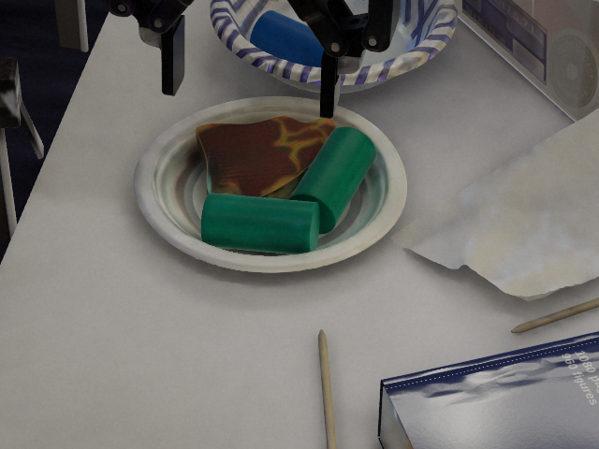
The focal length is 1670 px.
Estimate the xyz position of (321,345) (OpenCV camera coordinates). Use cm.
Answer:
(1.1, 6.2, 85.5)

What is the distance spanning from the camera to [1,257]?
1.998 metres

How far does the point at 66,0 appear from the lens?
1.066m

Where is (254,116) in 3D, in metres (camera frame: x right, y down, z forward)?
(-0.027, -0.064, 0.984)

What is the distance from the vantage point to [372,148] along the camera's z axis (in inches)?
36.99

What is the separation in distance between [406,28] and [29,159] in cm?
115.6

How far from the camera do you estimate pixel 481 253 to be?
35.09 inches

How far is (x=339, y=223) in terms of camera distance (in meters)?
0.927

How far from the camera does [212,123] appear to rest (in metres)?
0.976

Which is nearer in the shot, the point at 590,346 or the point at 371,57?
the point at 590,346

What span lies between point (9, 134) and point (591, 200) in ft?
4.436

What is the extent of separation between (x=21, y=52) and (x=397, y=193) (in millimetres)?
1462

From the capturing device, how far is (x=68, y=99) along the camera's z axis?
7.304 feet

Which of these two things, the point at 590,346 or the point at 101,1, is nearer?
the point at 590,346

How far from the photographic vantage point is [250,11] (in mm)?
1052

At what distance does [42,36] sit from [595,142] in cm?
148.5

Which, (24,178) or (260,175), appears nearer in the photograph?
(260,175)
